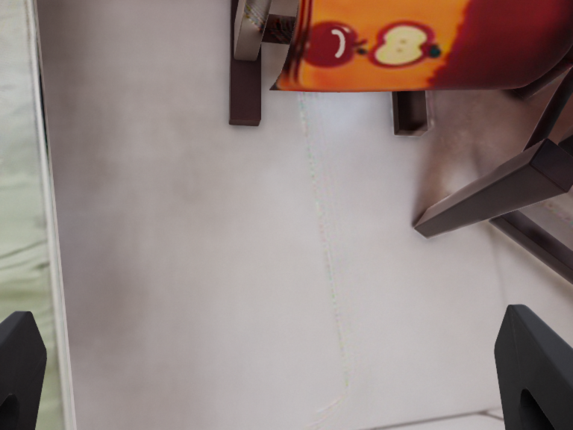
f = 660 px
<question>Is the spot at <255, 2> located more distant from the camera compared to the spot at <19, 54>? Return JSON.</question>
<answer>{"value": true}</answer>
<question>camera to the spot at <572, 275> distance pls
In centimetres, please. Return JSON.</question>
<answer>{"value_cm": 84.5}</answer>
<question>Given the stool at pixel <254, 23> and the spot at <531, 66>, return the one closer to the camera. Return JSON.</question>
<answer>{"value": "spot at <531, 66>"}</answer>
<question>What's the camera depth reading for the spot at <10, 421>? In centimetres, please. Return JSON.</question>
<answer>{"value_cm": 11.7}</answer>
